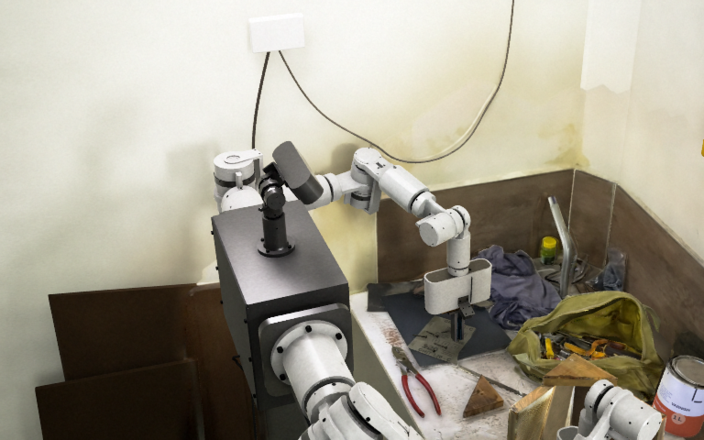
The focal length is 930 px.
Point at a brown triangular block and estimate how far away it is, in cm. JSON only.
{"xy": [477, 401], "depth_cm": 204.7}
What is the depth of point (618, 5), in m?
2.187
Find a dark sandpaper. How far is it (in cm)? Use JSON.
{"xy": [391, 290], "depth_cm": 244.5}
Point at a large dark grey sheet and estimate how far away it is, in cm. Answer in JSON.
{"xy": [401, 305], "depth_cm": 238.2}
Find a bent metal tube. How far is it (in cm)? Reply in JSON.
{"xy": [561, 222], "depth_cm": 236.2}
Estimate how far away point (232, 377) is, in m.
2.447
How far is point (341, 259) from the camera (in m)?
2.424
